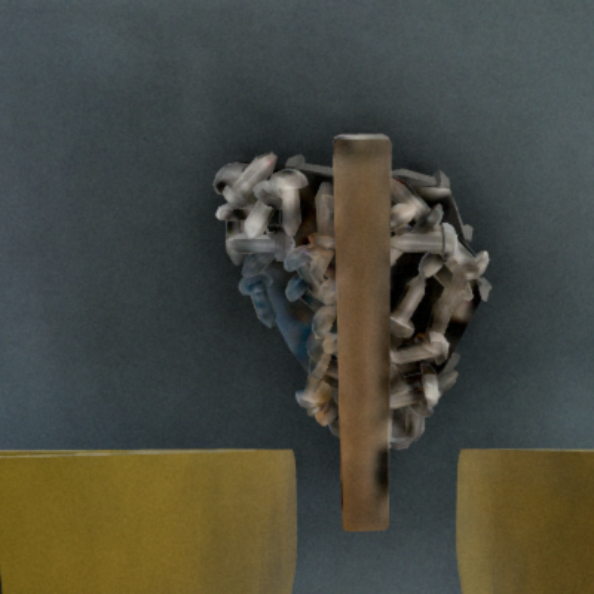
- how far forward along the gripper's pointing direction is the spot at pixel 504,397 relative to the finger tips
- Looks like 0.4 inches.
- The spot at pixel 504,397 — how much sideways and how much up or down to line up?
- Approximately 0.7 inches right and 0.4 inches up.
